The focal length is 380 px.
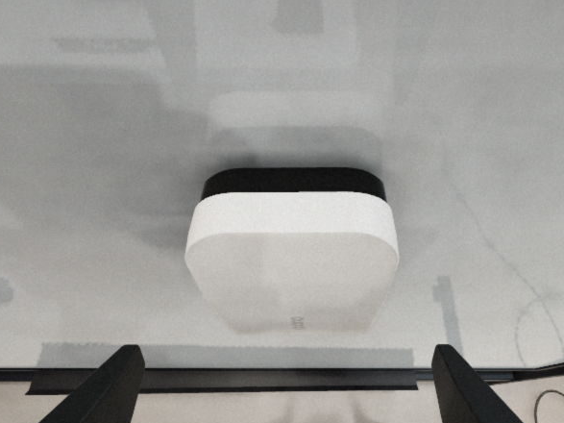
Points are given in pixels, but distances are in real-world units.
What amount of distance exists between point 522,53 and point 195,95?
0.07m

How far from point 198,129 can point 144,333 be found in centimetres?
30.4

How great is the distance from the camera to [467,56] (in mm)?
77

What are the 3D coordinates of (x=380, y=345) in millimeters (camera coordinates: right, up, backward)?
(106, -143, -404)

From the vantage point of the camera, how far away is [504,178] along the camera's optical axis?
116 millimetres

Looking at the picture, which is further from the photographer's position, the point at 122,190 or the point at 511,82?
the point at 122,190

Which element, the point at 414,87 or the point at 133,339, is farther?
the point at 133,339

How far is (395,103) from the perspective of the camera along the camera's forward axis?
0.09 meters

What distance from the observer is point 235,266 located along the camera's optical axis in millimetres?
110

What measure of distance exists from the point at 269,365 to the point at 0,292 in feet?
1.34

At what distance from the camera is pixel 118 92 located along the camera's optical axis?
91mm

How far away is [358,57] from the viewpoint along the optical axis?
7.9 cm

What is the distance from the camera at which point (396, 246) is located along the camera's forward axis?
0.333 ft

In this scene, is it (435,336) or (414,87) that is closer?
(414,87)

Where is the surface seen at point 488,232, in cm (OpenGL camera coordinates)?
(8.4, -0.8, -15.1)

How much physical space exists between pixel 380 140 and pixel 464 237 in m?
0.08

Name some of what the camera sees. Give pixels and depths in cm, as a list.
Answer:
- whiteboard eraser (338, 233): 9.7 cm

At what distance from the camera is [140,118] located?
9.9cm
